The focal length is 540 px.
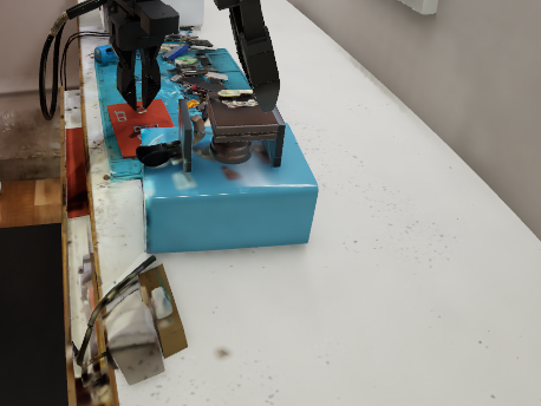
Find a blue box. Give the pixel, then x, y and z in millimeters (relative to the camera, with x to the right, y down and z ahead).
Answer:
[223, 171], at (-57, -38, 665)

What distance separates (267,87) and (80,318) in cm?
35.9

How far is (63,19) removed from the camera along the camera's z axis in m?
1.101

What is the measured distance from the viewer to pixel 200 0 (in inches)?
48.11

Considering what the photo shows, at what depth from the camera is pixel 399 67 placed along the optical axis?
3.432 ft

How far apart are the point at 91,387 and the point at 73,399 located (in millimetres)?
31

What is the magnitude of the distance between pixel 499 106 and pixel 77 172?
685 millimetres

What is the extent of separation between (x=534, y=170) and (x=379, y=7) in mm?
505

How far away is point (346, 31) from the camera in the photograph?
1221 millimetres

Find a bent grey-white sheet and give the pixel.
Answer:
(134,314)

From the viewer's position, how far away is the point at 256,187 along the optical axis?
0.648 meters

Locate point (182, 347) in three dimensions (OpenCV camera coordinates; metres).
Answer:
(-0.088, 0.156, 0.563)

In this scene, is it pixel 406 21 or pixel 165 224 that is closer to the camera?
pixel 165 224

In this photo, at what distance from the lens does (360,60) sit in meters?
1.187

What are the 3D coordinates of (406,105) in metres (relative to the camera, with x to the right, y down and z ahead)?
(0.274, -0.183, 1.048)

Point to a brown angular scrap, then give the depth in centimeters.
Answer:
[169,342], 55.9 centimeters

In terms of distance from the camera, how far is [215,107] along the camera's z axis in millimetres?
646

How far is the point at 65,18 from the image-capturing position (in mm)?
1101
